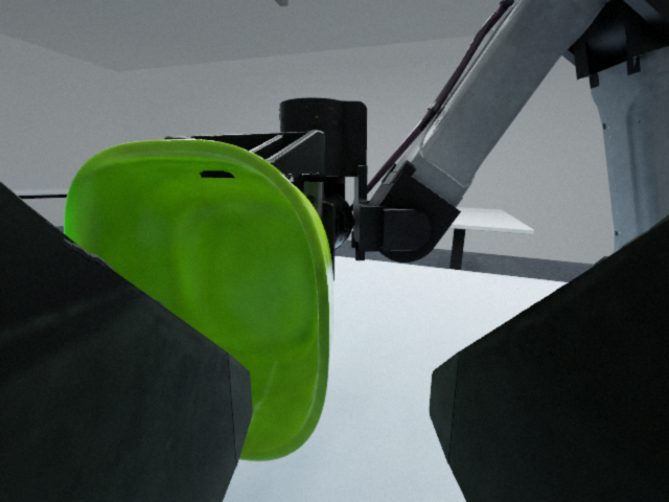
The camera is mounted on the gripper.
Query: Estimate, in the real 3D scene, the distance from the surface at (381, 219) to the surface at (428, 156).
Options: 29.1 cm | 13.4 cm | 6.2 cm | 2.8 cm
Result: 6.2 cm
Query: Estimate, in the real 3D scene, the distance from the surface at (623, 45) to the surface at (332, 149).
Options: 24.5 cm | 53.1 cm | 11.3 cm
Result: 24.5 cm
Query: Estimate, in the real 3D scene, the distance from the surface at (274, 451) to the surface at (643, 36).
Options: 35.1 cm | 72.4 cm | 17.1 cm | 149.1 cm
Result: 35.1 cm
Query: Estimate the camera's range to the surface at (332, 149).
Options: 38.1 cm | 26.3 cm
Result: 26.3 cm
